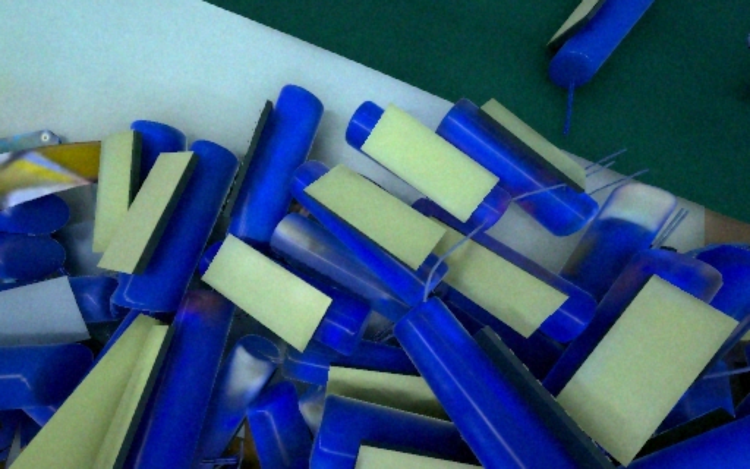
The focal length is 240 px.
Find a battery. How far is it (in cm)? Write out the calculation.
Pixel: (500, 403)
Edges: (461, 436), (531, 373)
Size in the image = √((531 − 461)² + (436 − 373)²) = 94 px
Real size ≈ 2.3 cm
Distance = focal length × real size / size in the image = 240 × 2.3 / 94 = 5.9 cm
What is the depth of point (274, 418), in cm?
8.7
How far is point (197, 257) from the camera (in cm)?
9.4
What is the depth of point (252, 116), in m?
0.12
